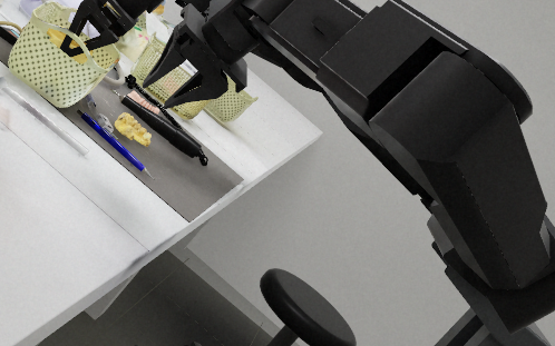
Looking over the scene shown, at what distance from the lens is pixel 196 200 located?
126.2cm

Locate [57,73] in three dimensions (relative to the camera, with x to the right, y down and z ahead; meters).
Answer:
(-0.282, -0.127, 1.114)

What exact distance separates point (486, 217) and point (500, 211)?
19 millimetres

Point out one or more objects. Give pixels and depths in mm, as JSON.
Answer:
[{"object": "silver metal handle", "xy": [40, 115], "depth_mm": 1050}, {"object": "stool", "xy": [322, 323], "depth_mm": 2256}]

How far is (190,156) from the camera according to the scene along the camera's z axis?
1447 millimetres

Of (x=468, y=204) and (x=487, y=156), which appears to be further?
(x=468, y=204)

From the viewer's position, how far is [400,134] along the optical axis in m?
0.699

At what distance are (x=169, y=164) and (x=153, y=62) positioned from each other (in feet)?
1.255

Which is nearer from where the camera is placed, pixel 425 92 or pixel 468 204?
pixel 425 92

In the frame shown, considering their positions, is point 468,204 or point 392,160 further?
point 392,160

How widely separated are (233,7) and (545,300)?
0.478m

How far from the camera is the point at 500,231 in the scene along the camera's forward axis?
82.3 centimetres

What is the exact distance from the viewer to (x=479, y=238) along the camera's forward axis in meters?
0.830

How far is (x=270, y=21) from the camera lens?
89.4cm

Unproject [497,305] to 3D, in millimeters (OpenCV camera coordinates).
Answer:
(248, 149, 986)

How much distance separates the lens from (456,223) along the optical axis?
801mm

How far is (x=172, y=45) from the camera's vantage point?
97.4 centimetres

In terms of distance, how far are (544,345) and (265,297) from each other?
3.812 feet
